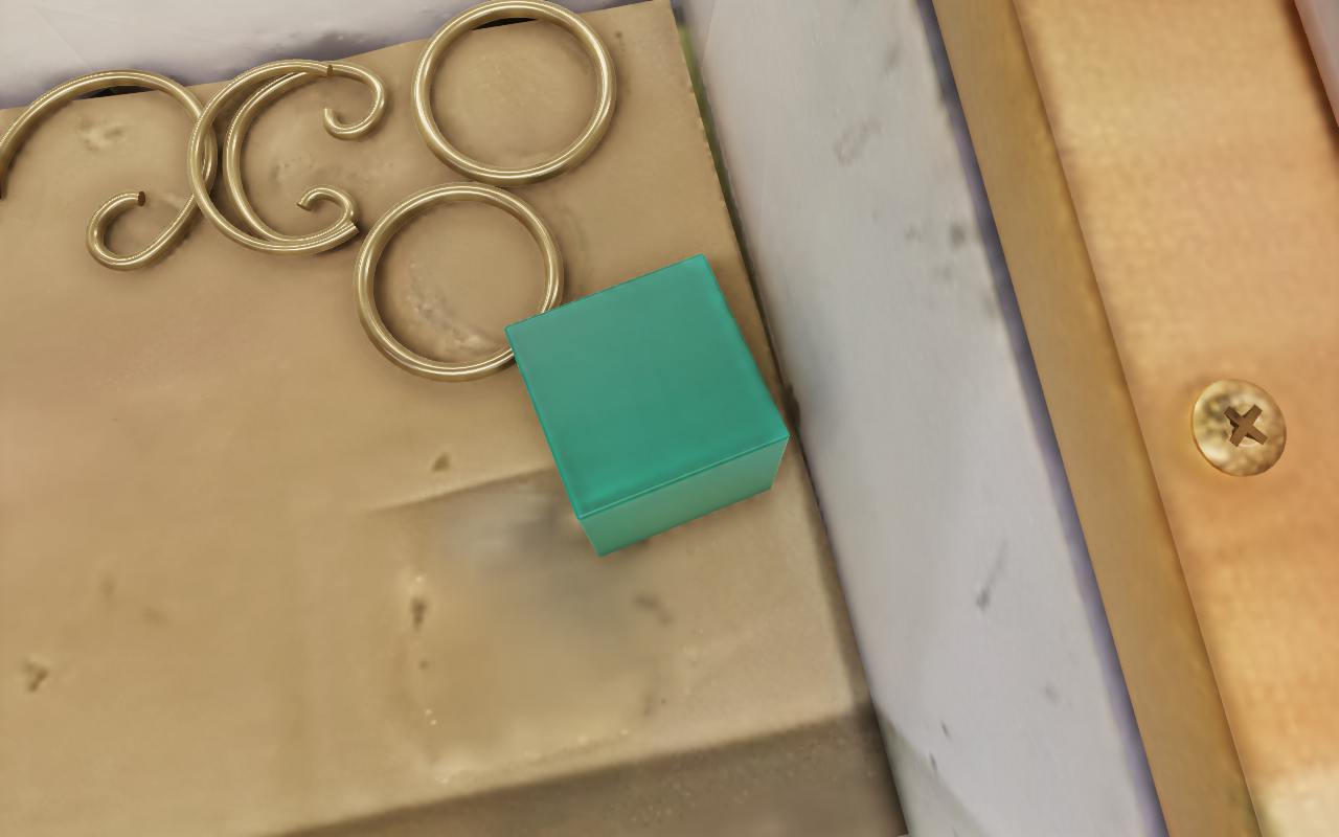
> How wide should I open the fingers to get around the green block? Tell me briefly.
To fit around the green block, the fingers should spread 2.9cm.
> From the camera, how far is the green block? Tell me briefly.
The green block sits 12.2cm from the camera.
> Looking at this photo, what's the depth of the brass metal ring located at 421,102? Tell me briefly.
From the viewpoint of this photo, the brass metal ring located at 421,102 is 16.3cm away.
